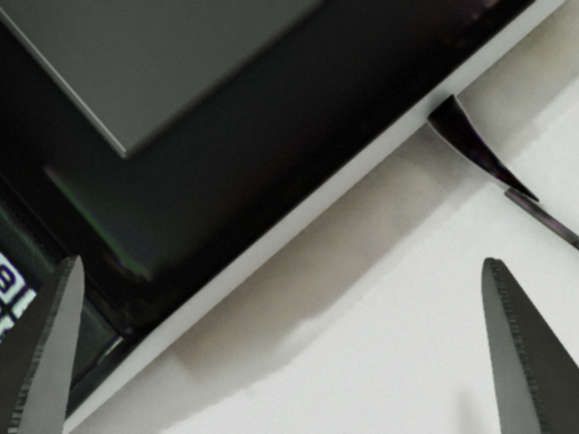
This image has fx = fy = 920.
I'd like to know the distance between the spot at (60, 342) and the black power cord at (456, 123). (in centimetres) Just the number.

24.5

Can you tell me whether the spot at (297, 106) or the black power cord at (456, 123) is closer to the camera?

spot at (297, 106)

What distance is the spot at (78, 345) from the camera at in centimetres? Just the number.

27.1

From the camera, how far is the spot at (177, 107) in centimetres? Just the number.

27.4

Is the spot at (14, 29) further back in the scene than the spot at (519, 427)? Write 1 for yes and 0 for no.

1

